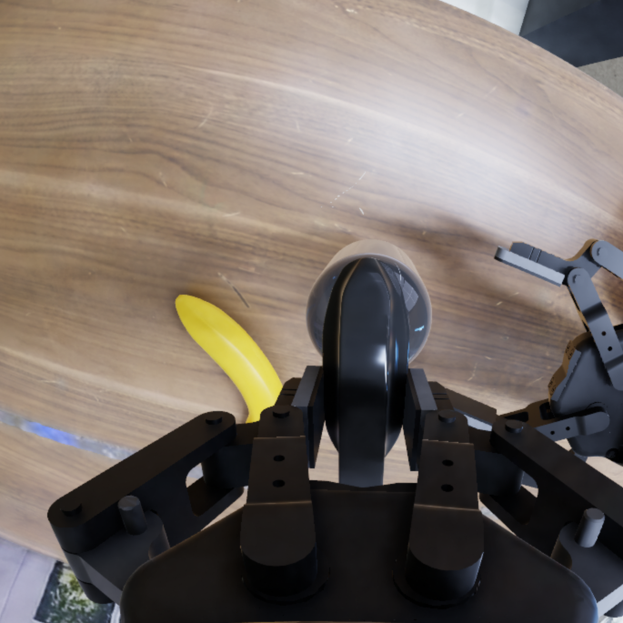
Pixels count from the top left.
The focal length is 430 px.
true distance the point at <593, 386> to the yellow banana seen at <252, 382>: 25 centimetres
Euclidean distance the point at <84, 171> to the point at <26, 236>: 8 centimetres
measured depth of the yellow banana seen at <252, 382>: 34 centimetres
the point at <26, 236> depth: 33 centimetres
